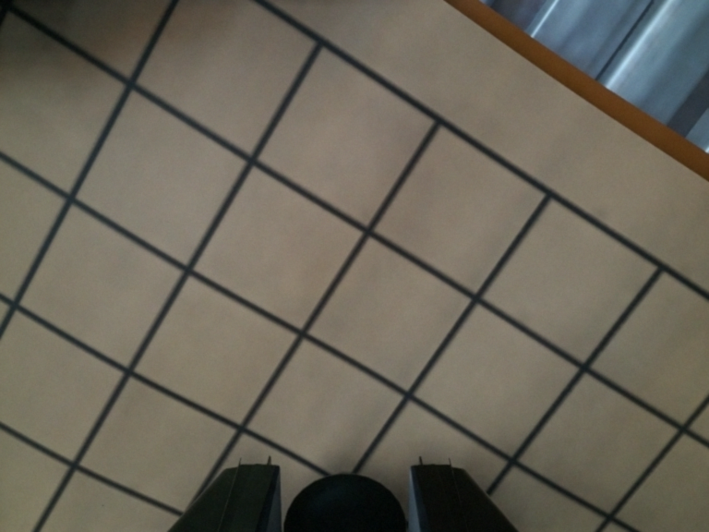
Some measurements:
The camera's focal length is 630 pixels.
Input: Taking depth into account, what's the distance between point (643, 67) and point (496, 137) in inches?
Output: 1.3in
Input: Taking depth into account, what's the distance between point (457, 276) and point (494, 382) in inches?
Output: 0.8in
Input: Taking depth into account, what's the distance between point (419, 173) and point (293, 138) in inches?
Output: 0.9in
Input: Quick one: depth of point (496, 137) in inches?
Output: 4.3in
